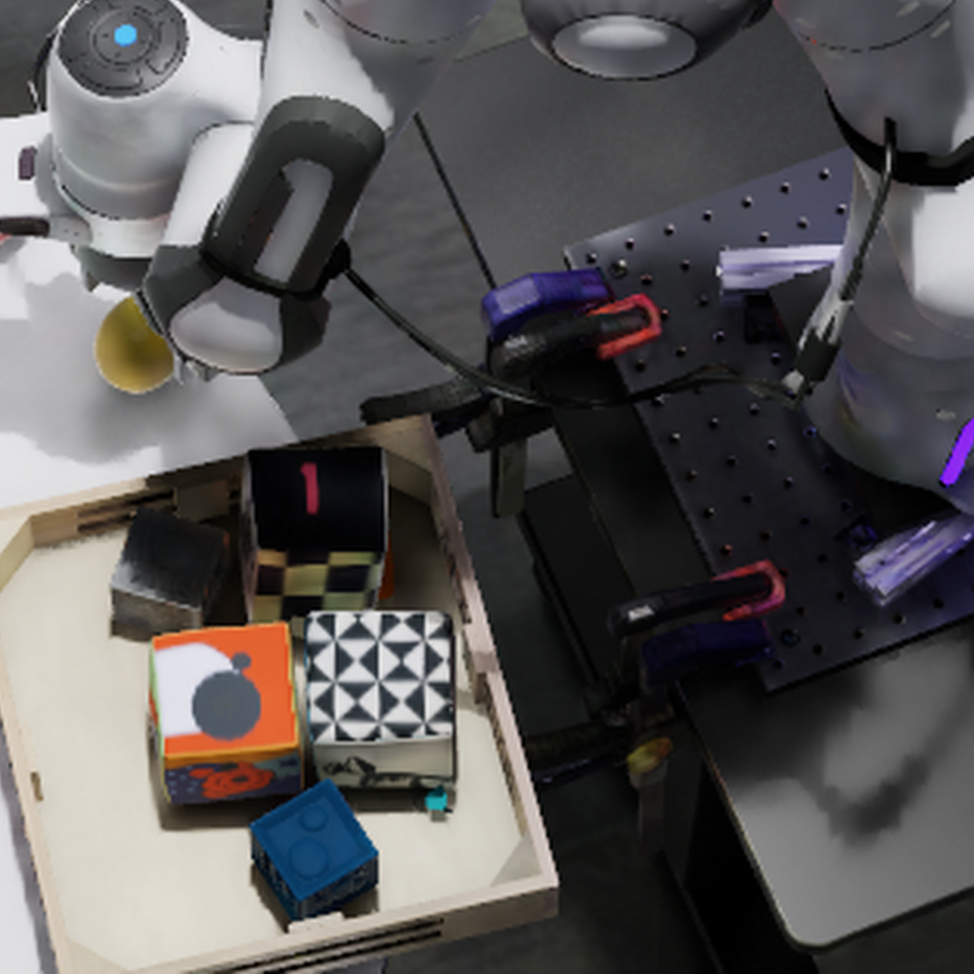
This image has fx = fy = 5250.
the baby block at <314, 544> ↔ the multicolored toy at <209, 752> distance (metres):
0.14
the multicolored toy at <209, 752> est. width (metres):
0.08
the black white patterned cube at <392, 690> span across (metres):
0.08
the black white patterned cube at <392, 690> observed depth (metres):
2.96
